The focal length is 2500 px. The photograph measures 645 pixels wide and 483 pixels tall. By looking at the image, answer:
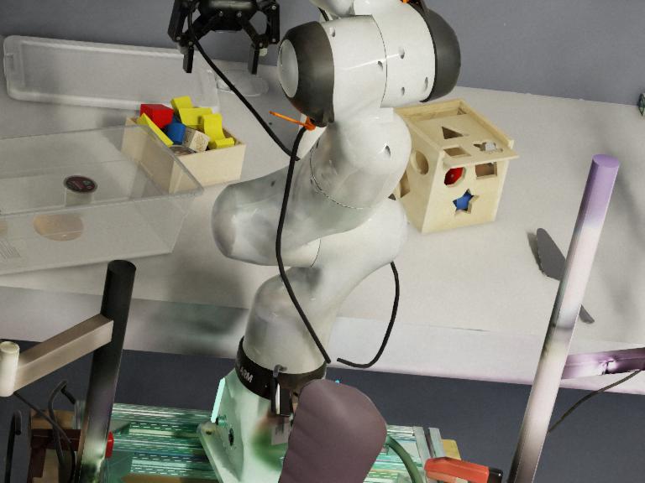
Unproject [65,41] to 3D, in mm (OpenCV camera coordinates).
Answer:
(-419, -326, 4061)

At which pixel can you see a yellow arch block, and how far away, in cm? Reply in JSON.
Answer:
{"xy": [209, 124], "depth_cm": 377.7}

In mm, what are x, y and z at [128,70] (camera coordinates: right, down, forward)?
(-312, -277, 4023)

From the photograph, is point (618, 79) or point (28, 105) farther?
point (618, 79)

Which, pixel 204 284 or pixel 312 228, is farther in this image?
pixel 204 284

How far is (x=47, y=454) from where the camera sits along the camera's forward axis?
332.1 centimetres

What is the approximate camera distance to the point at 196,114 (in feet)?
12.452

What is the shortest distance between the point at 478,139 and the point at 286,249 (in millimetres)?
728

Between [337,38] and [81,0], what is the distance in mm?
1252

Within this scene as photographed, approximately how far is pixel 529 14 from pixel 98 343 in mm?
1435

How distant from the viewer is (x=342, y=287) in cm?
318.5

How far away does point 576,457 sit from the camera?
4.648 meters

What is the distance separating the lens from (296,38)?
9.433 ft

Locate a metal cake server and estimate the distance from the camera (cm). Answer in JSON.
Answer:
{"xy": [547, 245], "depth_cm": 375.9}

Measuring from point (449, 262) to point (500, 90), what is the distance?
0.606 metres

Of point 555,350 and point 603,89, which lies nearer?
point 555,350

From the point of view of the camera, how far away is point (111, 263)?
9.647 feet

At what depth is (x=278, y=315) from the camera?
3200 millimetres

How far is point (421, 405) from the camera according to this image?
4.546m
